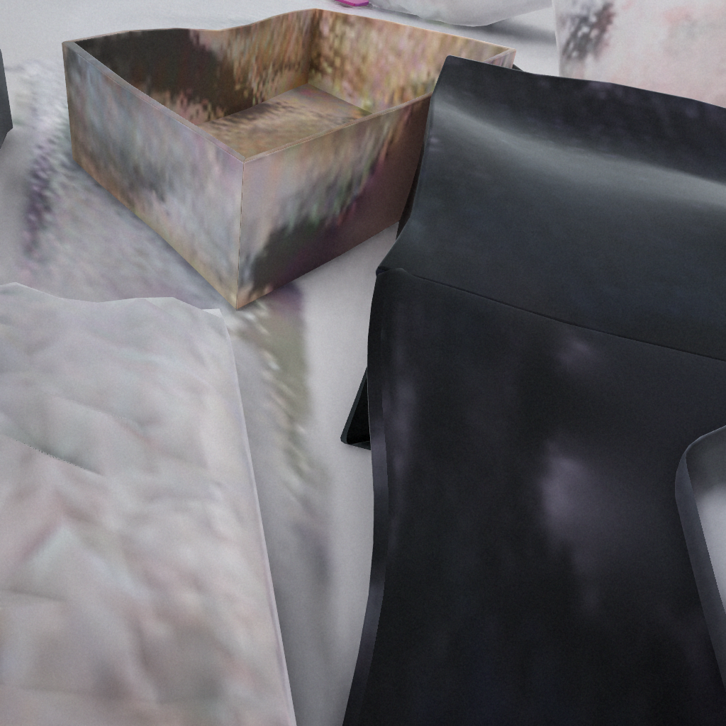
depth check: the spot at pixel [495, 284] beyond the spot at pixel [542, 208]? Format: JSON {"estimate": false}
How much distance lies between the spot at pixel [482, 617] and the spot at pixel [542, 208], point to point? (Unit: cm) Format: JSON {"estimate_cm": 11.0}
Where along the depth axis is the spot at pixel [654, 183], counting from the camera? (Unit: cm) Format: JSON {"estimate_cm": 20.5}
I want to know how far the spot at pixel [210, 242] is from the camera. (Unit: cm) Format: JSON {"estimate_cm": 20.6}
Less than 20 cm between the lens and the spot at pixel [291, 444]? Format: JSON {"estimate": true}
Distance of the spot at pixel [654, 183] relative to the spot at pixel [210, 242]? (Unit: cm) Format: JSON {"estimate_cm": 12.8}
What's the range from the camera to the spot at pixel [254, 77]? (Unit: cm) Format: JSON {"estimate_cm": 37.0}
